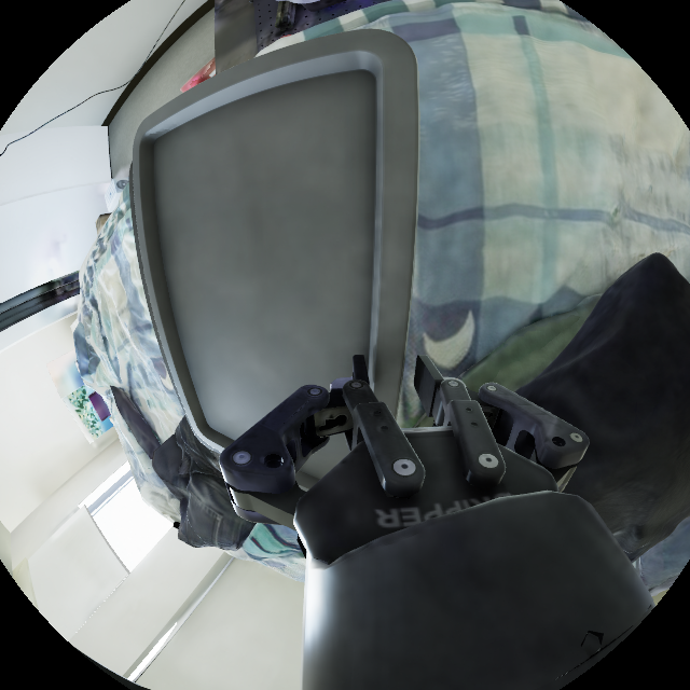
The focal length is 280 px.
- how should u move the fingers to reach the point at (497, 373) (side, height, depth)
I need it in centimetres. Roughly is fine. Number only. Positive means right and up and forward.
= 11, -3, 4
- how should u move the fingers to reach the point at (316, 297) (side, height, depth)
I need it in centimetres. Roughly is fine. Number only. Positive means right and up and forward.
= -4, 4, 2
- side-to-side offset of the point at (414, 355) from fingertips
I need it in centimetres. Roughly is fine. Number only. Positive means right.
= 4
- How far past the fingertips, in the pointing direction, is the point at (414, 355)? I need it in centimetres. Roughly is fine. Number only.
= 9
